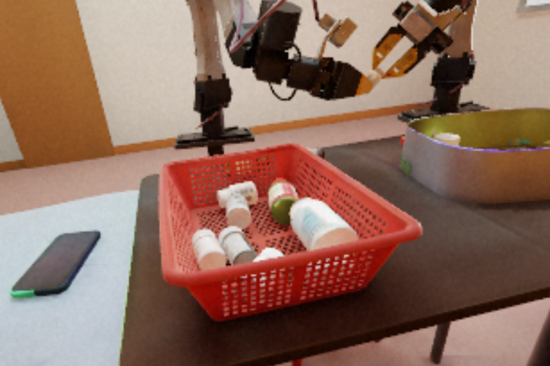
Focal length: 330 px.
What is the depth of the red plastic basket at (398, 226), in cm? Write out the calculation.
True size: about 22.6 cm
Edge pixels: (161, 246), (399, 209)
Apparent size = sqrt((399 - 161)^2 + (246 - 209)^2) = 241 px
Depth = focal length * true size / apparent size = 330 * 22.6 / 241 = 30.9 cm
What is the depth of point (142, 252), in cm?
43.8
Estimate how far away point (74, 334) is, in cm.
35.1
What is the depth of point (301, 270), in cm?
28.4
